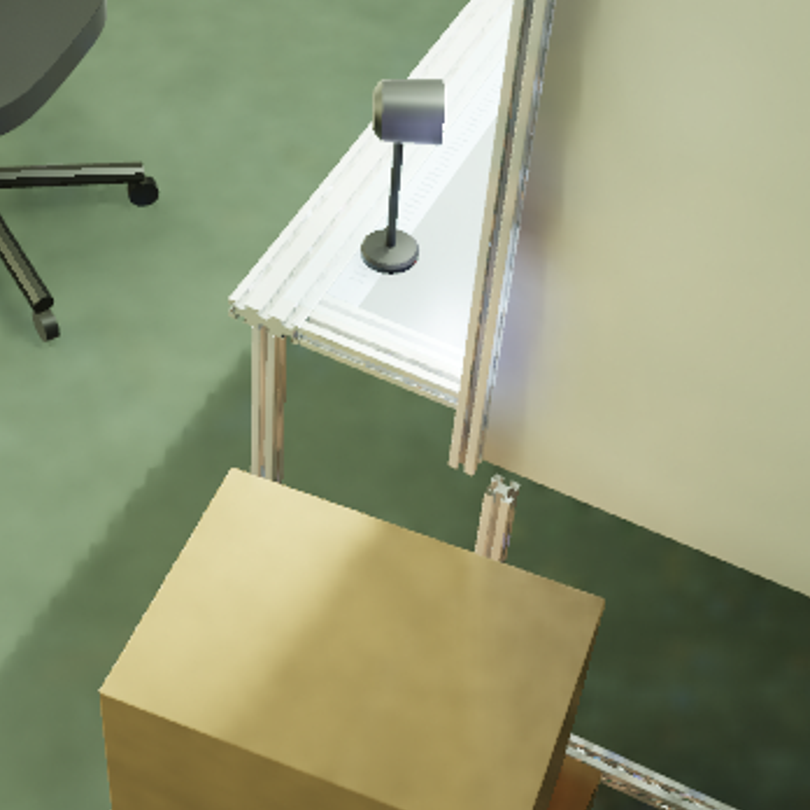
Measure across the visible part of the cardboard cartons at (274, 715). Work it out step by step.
Real size ≈ 43.1 cm
Edges: (100, 713), (574, 720)
Size in pixels = √((574 - 100)² + (720 - 713)²) = 474 px
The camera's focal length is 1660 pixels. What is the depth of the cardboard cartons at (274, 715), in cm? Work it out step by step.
Depth = focal length × real size / size in pixels = 1660 × 43.1 / 474 = 150.9 cm
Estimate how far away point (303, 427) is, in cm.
272.5
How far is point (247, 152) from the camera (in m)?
3.207
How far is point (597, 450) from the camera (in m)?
1.727
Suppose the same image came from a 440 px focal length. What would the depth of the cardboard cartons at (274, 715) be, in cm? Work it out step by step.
Depth = focal length × real size / size in pixels = 440 × 43.1 / 474 = 40.0 cm
